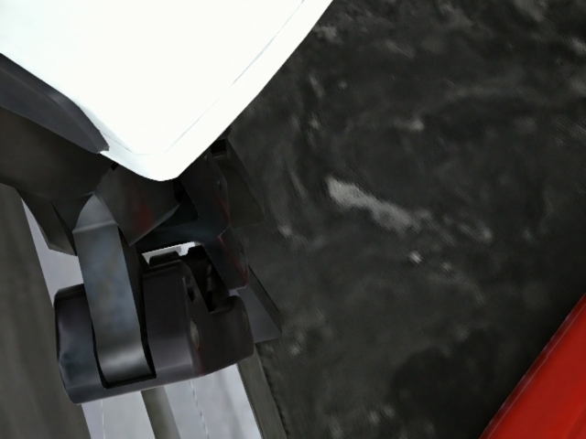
(1) What's the camera depth reading for point (112, 341)? I need it in centimetres.
Solution: 34.2
(2) How much farther than point (582, 178) is point (64, 399) from the camera? I need it in centimetres.
Solution: 90.1
(3) Where along the depth axis is point (164, 283), counting from the camera? I need it in centimetres.
Solution: 34.4
(4) For my depth test, please say which of point (121, 209) and point (214, 80) is the farther object.
Solution: point (121, 209)
